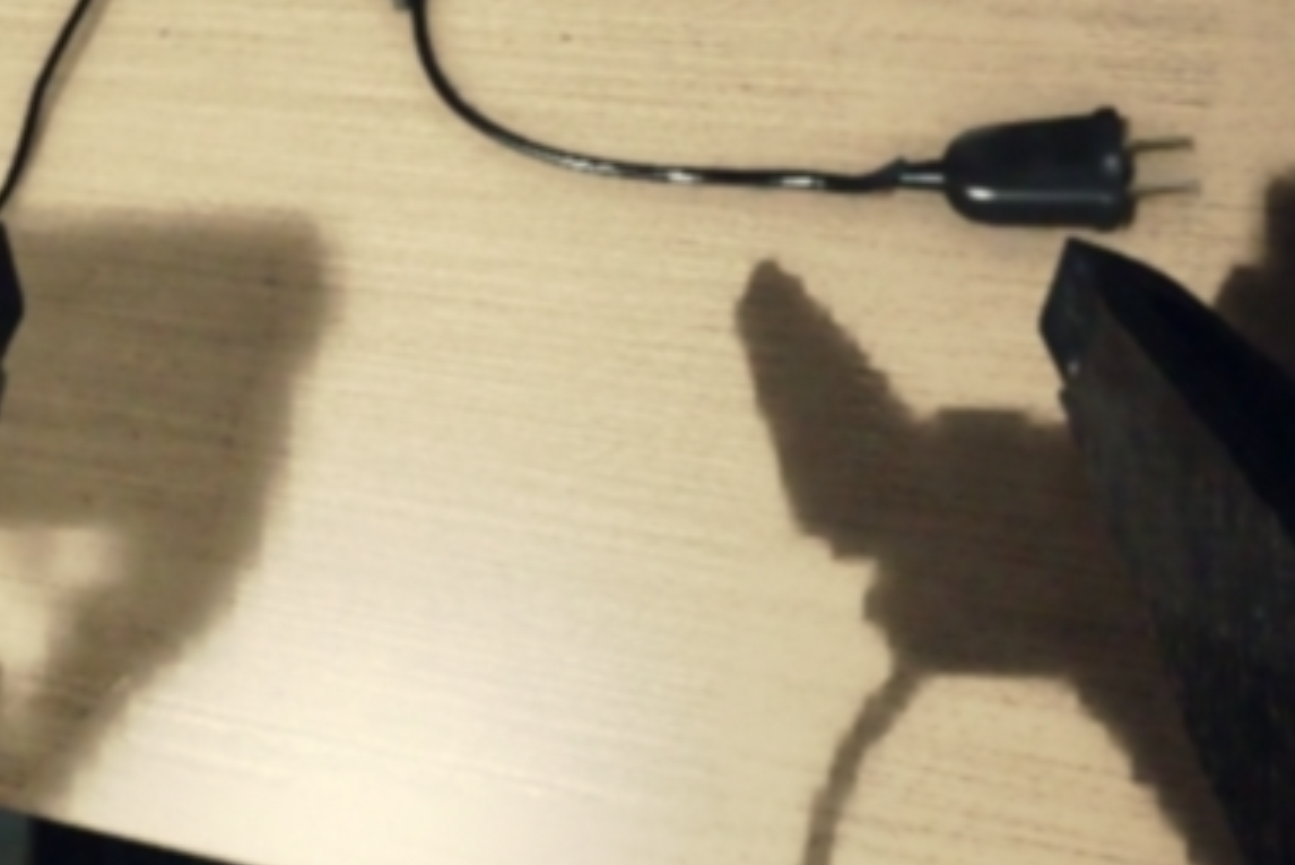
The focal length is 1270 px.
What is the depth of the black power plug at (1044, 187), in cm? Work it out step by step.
Actual size ≈ 2.5 cm
Opposite edges: (1044, 118), (1044, 226)
Apparent size = 226 - 118 = 108 px
Distance = focal length * actual size / apparent size = 1270 * 2.5 / 108 = 29.4 cm
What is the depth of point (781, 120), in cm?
31.3
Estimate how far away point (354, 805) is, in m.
0.291
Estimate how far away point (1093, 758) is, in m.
0.262
